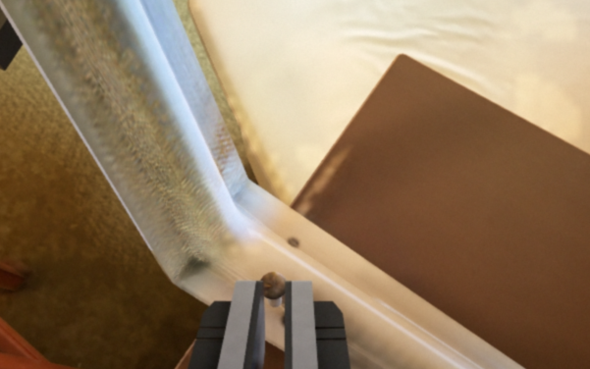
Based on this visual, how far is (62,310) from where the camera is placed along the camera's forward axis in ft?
3.270

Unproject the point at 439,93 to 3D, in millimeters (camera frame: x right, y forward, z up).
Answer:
(50, 206, 31)

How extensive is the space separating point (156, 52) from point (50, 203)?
41.29 inches

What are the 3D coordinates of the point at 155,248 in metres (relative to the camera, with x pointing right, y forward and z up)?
(-0.037, 0.160, -0.017)

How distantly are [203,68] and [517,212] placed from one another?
1026mm

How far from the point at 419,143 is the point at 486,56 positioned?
1.532 ft

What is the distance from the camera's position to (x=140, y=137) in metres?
0.121

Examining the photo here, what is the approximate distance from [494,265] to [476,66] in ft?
1.564

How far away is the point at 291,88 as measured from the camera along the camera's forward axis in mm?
627

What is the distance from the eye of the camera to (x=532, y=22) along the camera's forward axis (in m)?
0.635

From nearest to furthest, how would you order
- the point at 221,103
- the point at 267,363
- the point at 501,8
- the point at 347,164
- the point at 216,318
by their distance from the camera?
1. the point at 216,318
2. the point at 267,363
3. the point at 347,164
4. the point at 501,8
5. the point at 221,103

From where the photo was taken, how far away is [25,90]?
45.66 inches

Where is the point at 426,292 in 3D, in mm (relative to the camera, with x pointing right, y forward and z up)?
(40, 182, -33)

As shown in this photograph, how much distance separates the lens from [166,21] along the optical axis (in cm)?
11.4

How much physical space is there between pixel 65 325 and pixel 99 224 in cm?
17.8

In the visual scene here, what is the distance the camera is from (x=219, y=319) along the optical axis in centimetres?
13.9

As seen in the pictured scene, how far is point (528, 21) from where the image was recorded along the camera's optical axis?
0.636m

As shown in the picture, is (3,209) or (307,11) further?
(3,209)

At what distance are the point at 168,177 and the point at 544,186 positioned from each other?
12.3 centimetres

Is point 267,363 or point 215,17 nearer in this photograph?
point 267,363

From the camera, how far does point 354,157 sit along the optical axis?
0.650ft

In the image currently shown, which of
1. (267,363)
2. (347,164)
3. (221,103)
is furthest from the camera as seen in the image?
(221,103)

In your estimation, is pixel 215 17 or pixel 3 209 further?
pixel 3 209
